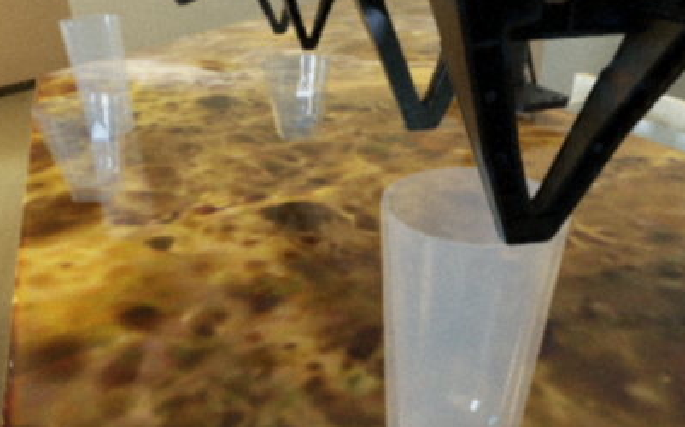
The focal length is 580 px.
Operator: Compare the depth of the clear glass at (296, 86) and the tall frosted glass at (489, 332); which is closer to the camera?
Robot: The tall frosted glass is closer.
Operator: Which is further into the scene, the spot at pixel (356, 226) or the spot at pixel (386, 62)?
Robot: Looks like the spot at pixel (356, 226).
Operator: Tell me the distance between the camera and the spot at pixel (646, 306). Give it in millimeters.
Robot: It's roughly 383 mm from the lens.
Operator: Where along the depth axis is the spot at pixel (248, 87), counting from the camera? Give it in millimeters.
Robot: Depth: 897 mm.
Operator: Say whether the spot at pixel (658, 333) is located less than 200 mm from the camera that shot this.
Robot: No.
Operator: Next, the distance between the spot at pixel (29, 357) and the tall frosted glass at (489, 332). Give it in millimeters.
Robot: That's roughly 280 mm.
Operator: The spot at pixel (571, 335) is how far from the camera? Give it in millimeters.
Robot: Close to 357 mm.
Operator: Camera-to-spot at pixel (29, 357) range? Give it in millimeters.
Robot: 340 mm, roughly.
